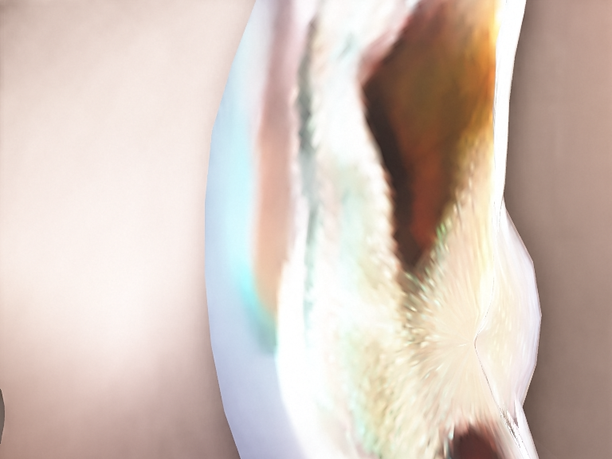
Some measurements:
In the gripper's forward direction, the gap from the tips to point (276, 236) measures 2.9 cm.
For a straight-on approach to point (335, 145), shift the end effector 0.5 cm left and 1.7 cm up.
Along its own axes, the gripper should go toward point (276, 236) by 1.3 cm left and 0.3 cm up.
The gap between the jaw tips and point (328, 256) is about 2.5 cm.
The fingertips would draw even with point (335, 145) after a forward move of 3.0 cm.
